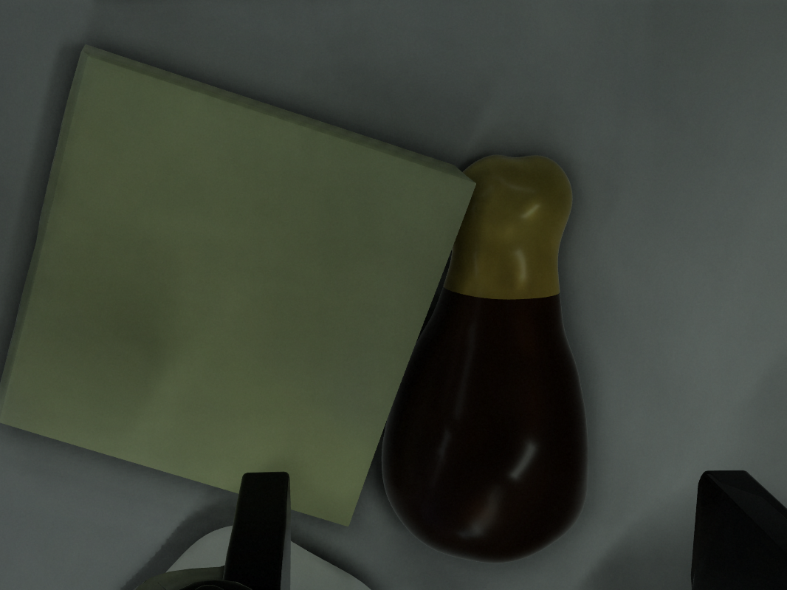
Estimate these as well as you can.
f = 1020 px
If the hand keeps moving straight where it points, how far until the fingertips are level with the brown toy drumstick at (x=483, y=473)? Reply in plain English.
Looks like 3.6cm.

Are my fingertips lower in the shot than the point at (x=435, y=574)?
No.

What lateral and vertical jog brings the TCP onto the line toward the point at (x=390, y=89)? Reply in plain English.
1.2cm to the left and 6.5cm up to line up with the point at (x=390, y=89).

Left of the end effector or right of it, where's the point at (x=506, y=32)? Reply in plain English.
For the point at (x=506, y=32), it's right.

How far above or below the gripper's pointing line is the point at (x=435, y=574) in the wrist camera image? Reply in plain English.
It's 4.4cm down.

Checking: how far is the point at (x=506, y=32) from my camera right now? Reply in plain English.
Roughly 20.2cm.

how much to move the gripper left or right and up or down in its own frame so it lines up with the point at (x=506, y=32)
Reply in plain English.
The in-plane displacement from the gripper axis to the point at (x=506, y=32) amounts to 1.1cm to the right and 7.6cm up.

